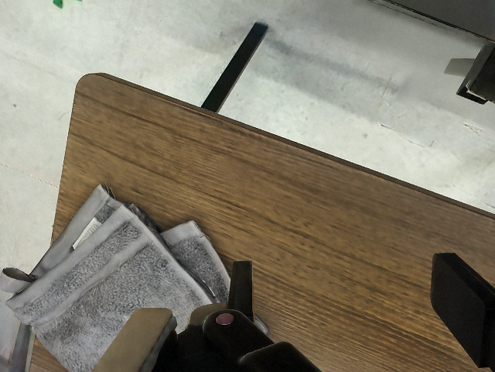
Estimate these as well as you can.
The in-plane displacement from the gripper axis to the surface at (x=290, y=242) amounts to 0.002 m to the left and 0.055 m down.
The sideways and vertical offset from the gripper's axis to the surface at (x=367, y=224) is 0.054 m to the right and 0.034 m down.
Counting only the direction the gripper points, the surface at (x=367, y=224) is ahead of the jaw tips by 0.157 m.
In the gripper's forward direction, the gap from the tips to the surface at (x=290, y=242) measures 0.170 m.
